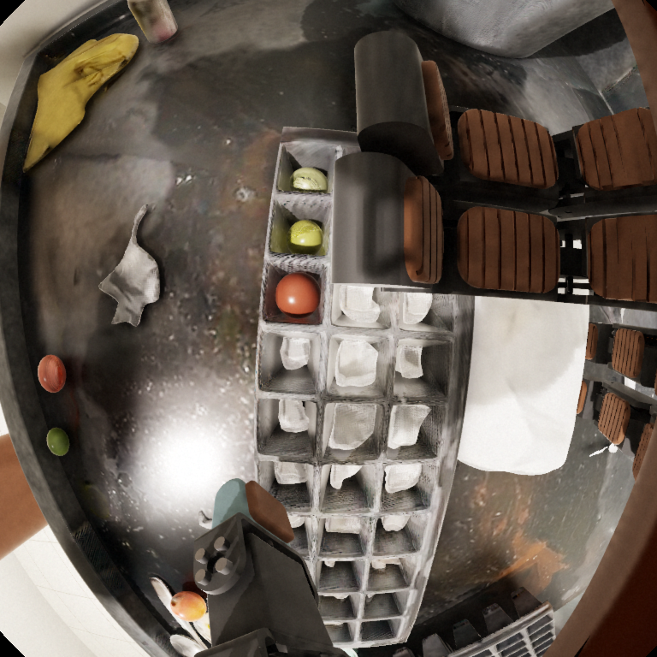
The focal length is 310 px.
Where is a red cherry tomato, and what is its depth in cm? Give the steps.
Location: (304, 298)
Opposite edges: (298, 272), (298, 319)
Size in pixels = 319 − 272 = 47 px
Physical size ≈ 2.0 cm
Distance from the camera = focal length × physical size ÷ size in pixels = 310 × 2.0 ÷ 47 = 13.2 cm
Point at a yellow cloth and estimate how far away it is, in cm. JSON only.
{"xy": [110, 56], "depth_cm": 13.5}
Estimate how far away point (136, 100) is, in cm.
15.2
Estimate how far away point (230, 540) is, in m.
0.06
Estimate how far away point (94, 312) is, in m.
0.15
